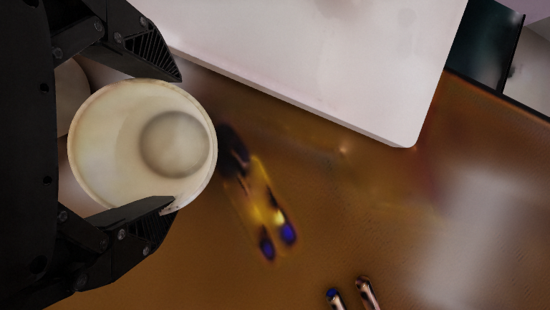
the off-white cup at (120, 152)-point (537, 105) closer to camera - The off-white cup at (120, 152)
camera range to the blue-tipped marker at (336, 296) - 27.8 centimeters
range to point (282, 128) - 27.2 centimeters
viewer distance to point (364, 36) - 25.1 centimeters
